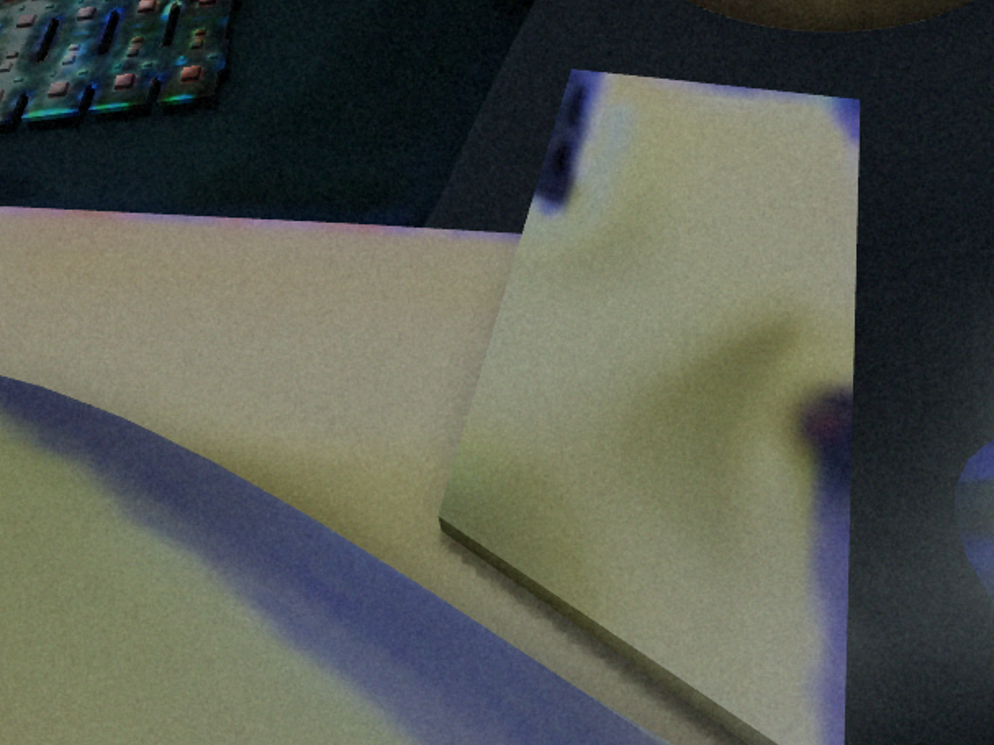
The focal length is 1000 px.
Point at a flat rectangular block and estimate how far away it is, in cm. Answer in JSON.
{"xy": [578, 449], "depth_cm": 15.5}
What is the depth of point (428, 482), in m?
0.16
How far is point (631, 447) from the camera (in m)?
0.15
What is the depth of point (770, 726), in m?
0.12
